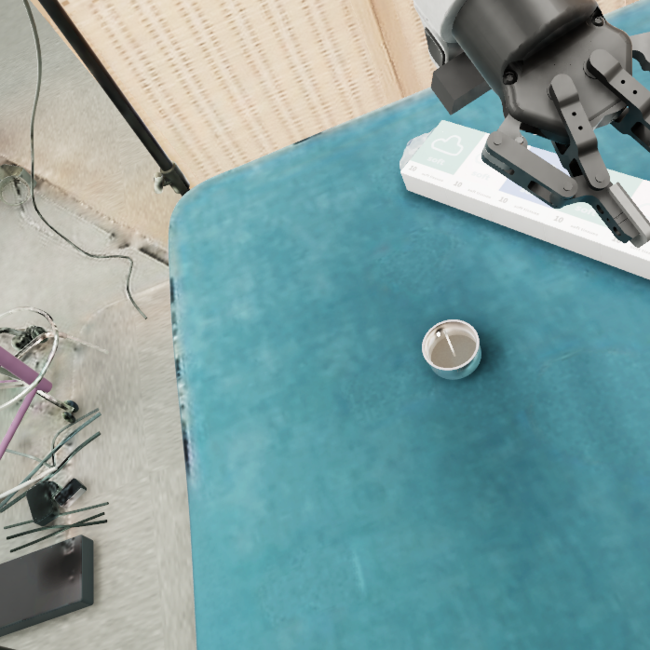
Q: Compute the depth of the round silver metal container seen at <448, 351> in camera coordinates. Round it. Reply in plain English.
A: Close to 66cm.
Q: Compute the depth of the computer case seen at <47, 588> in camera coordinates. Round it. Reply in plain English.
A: Close to 150cm.
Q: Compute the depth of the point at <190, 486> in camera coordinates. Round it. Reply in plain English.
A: Close to 69cm.
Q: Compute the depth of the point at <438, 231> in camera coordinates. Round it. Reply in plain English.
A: Close to 75cm.
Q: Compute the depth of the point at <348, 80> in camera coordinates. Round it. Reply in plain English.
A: Close to 138cm.
